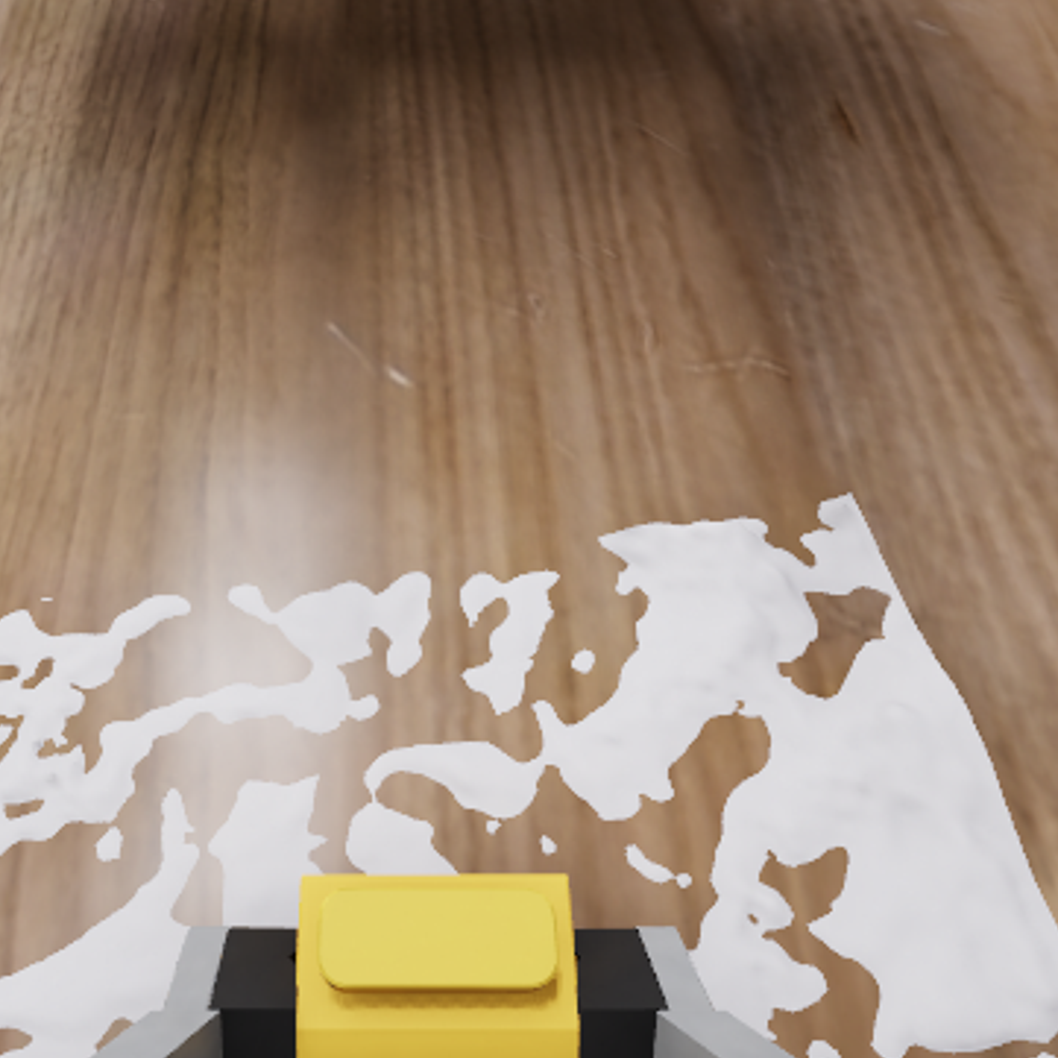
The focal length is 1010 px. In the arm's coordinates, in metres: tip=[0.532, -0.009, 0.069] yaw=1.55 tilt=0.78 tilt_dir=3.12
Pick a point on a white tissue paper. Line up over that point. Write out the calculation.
White tissue paper: at (722, 622)
Spot straight below the gripper: (425, 986)
Offset right in the image ≈ 0.053 m
Offset up in the image ≈ 0.058 m
Image right, in the arm's axes = (cos(yaw), sin(yaw)) = (cos(1.55), sin(1.55)) = (0.021, 1.000)
Image up, in the arm's axes = (-sin(yaw), cos(yaw)) = (-1.000, 0.021)
Move = offset right * image right + offset up * image up = 0.053 * (0.021, 1.000) + 0.058 * (-1.000, 0.021) = (-0.057, 0.054) m
Goal = tip + move = (0.532, -0.009) + (-0.057, 0.054) = (0.475, 0.045) m
Distance to move = sqrt((-0.057)^2 + 0.054^2) = 0.079 m
Already lined up (within 0.02 m)? 0.079 >= 0.02, so no
